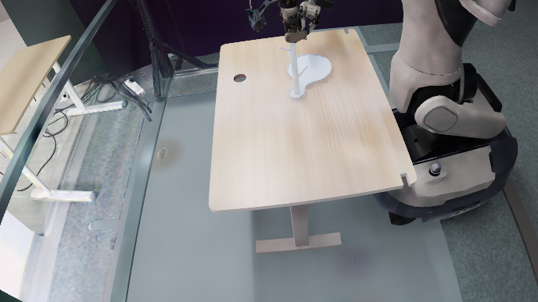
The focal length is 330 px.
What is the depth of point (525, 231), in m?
1.12
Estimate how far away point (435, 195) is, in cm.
108.2
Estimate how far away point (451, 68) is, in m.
0.90
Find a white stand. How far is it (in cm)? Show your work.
Location: (317, 70)
Edge pixels: (287, 73), (330, 63)
Size in pixels = √((330 - 287)² + (73 - 63)²) = 44 px
True size ≈ 17.0 cm
Distance = focal length · true size / size in pixels = 330 · 17.0 / 44 = 127.5 cm
